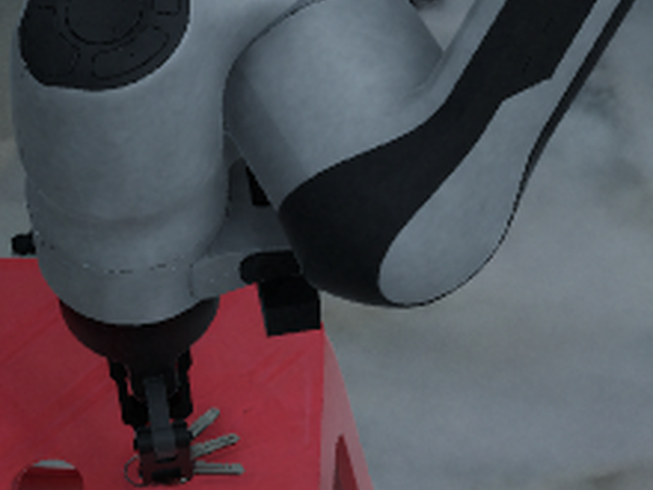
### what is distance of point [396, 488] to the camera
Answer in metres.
2.00 meters

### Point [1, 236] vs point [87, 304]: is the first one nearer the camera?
nope

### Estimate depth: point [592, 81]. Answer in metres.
2.18 meters

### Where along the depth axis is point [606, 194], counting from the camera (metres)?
2.13 meters

